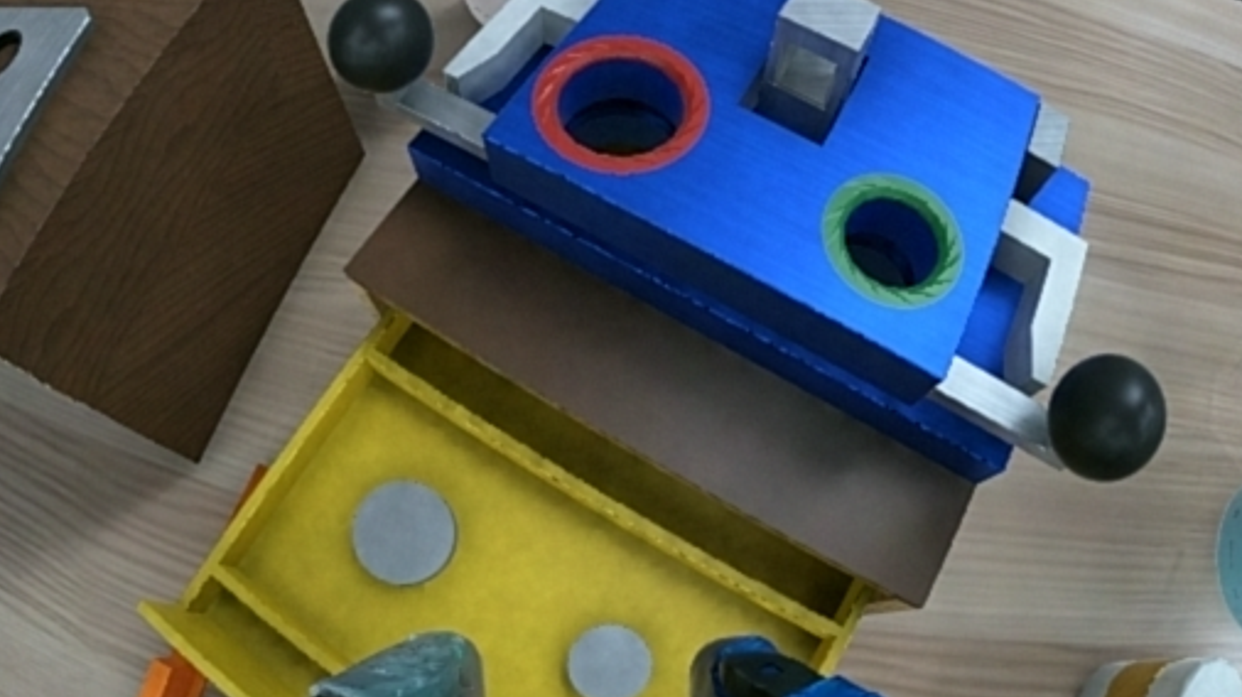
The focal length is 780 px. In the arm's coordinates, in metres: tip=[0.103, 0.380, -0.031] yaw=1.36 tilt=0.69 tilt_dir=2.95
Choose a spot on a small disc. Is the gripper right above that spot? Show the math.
Small disc: at (597, 656)
Going straight down, the gripper lands at: (594, 631)
Gap right in the image ≈ 0.000 m
Gap up in the image ≈ -0.005 m
Image right, in the arm's axes = (cos(yaw), sin(yaw)) = (cos(1.36), sin(1.36)) = (0.209, 0.978)
Image up, in the arm's axes = (-sin(yaw), cos(yaw)) = (-0.978, 0.209)
Move = gap right × image right + gap up × image up = 0.000 × (0.209, 0.978) + (-0.005) × (-0.978, 0.209) = (0.005, -0.001) m
Target = tip + move = (0.103, 0.380) + (0.005, -0.001) = (0.108, 0.379) m
Length of the move = √(0.005² + (-0.001)²) = 0.005 m
Lined up (within 0.02 m)? 0.005 < 0.02, so yes
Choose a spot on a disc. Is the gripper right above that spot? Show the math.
Disc: at (393, 538)
Going straight down, the gripper lands at: (594, 631)
Gap right in the image ≈ -0.045 m
Gap up in the image ≈ 0.019 m
Image right, in the arm's axes = (cos(yaw), sin(yaw)) = (cos(1.36), sin(1.36)) = (0.209, 0.978)
Image up, in the arm's axes = (-sin(yaw), cos(yaw)) = (-0.978, 0.209)
Move = gap right × image right + gap up × image up = -0.045 × (0.209, 0.978) + 0.019 × (-0.978, 0.209) = (-0.028, -0.040) m
Target = tip + move = (0.103, 0.380) + (-0.028, -0.040) = (0.075, 0.340) m
Length of the move = √((-0.028)² + (-0.040)²) = 0.049 m
Lined up (within 0.02 m)? 0.049 ≥ 0.02, so no
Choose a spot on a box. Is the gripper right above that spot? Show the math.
Box: at (811, 261)
Going straight down, the gripper lands at: (594, 631)
Gap right in the image ≈ 0.036 m
Gap up in the image ≈ 0.059 m
Image right, in the arm's axes = (cos(yaw), sin(yaw)) = (cos(1.36), sin(1.36)) = (0.209, 0.978)
Image up, in the arm's axes = (-sin(yaw), cos(yaw)) = (-0.978, 0.209)
Move = gap right × image right + gap up × image up = 0.036 × (0.209, 0.978) + 0.059 × (-0.978, 0.209) = (-0.050, 0.048) m
Target = tip + move = (0.103, 0.380) + (-0.050, 0.048) = (0.053, 0.428) m
Length of the move = √((-0.050)² + 0.048²) = 0.069 m
Lined up (within 0.02 m)? 0.069 ≥ 0.02, so no
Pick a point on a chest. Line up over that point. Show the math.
Chest: at (256, 158)
Going straight down, the gripper lands at: (594, 631)
Gap right in the image ≈ -0.113 m
Gap up in the image ≈ 0.141 m
Image right, in the arm's axes = (cos(yaw), sin(yaw)) = (cos(1.36), sin(1.36)) = (0.209, 0.978)
Image up, in the arm's axes = (-sin(yaw), cos(yaw)) = (-0.978, 0.209)
Move = gap right × image right + gap up × image up = -0.113 × (0.209, 0.978) + 0.141 × (-0.978, 0.209) = (-0.162, -0.081) m
Target = tip + move = (0.103, 0.380) + (-0.162, -0.081) = (-0.059, 0.299) m
Length of the move = √((-0.162)² + (-0.081)²) = 0.181 m
Lined up already (within 0.02 m)? 0.181 ≥ 0.02, so no
